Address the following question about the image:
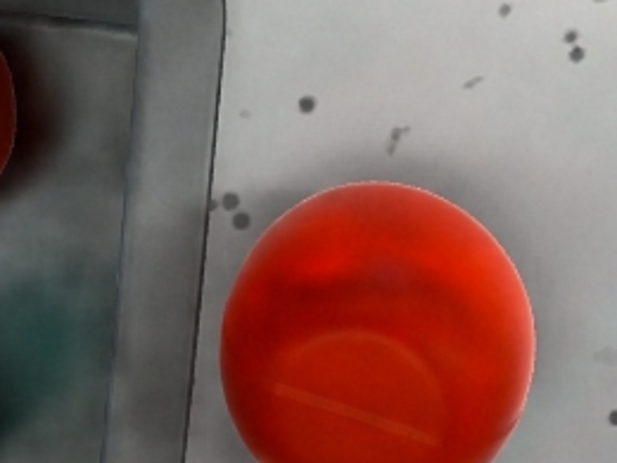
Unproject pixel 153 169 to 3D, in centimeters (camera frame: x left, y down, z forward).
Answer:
(2.6, -1.1, 12.9)

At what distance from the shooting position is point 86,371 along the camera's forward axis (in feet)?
0.677

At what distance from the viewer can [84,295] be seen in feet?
0.667

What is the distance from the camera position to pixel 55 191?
19.9 centimetres

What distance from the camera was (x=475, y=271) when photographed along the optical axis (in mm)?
99

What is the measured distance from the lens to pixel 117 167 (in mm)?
198

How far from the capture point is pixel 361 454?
96 mm

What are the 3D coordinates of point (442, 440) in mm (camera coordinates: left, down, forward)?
(-16, 25, 93)

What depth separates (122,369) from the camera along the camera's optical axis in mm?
134

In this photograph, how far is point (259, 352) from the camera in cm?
9.7

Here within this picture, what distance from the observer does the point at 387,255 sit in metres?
0.096

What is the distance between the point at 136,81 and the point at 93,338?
98 mm

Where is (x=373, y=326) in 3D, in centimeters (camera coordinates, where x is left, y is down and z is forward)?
(-0.8, 1.1, 9.2)
